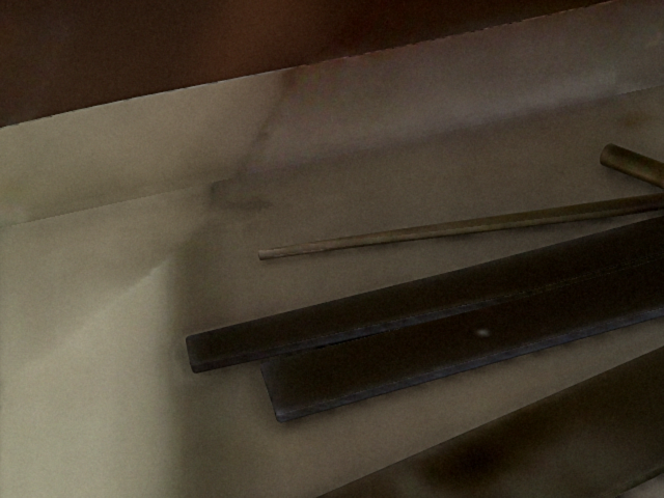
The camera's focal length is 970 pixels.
Who's closer to the camera, the surface at <397, 469> or the short brown rod at pixel <651, 167>? Use a full sentence.
Of the surface at <397, 469> and the short brown rod at pixel <651, 167>, the lower depth value goes to the surface at <397, 469>.
Who's closer to the camera, the long thin rod at pixel <523, 220> or the dark flat bar at pixel <321, 385>? Use a full sentence.
Of the long thin rod at pixel <523, 220> and the dark flat bar at pixel <321, 385>, the lower depth value goes to the dark flat bar.
Who's closer to the camera, the surface at <644, 497> or the surface at <413, 27>? Use a full sentence.
Of the surface at <644, 497> and the surface at <413, 27>, the lower depth value goes to the surface at <644, 497>.
I'd like to know the distance between the dark flat bar at pixel <321, 385> and the short brown rod at pixel <651, 167>. Use a full sentence.
Measured in 3D, the distance from the dark flat bar at pixel <321, 385> to the short brown rod at pixel <651, 167> is 9.9 centimeters.
